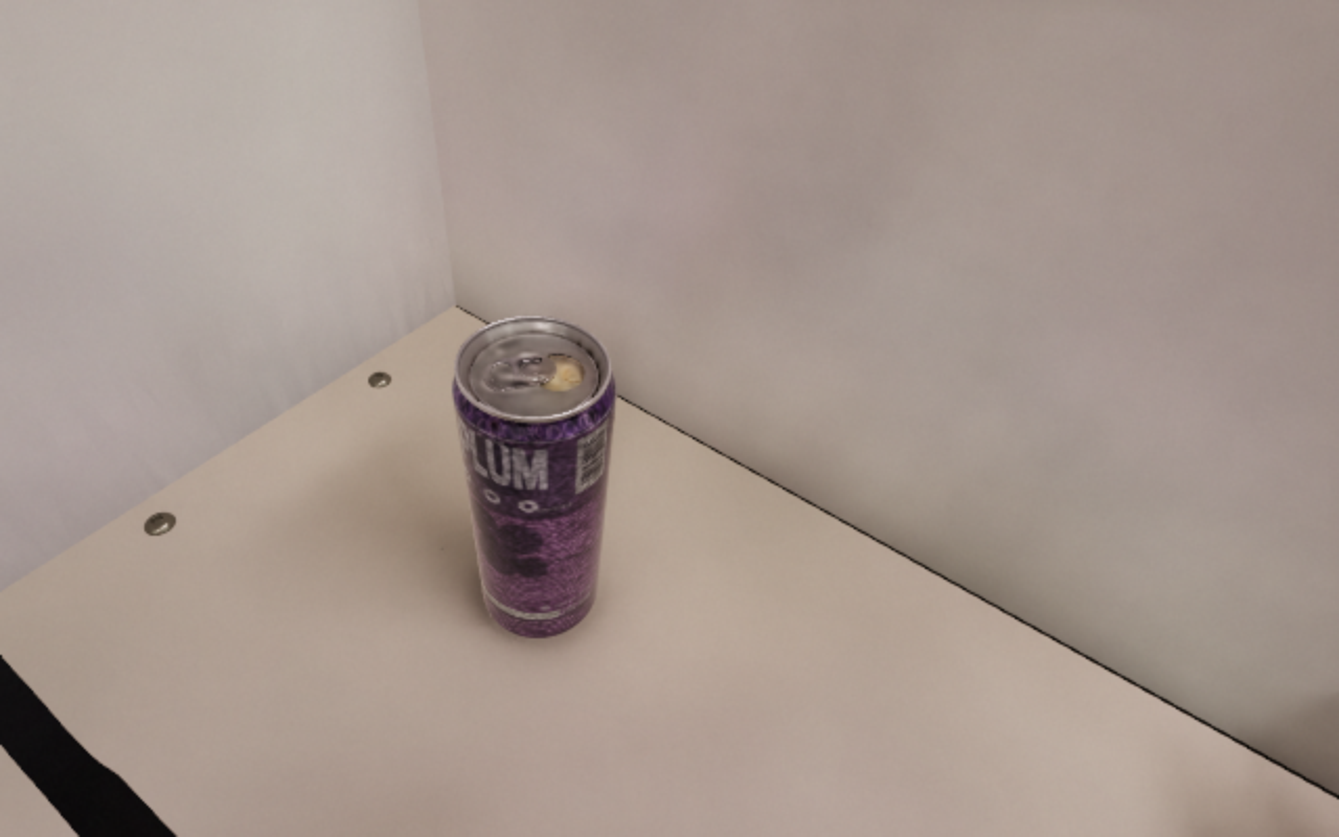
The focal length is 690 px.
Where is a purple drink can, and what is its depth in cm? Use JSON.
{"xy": [540, 419], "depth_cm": 22.2}
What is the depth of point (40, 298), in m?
0.278
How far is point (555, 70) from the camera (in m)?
0.338
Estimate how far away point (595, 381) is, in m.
0.244
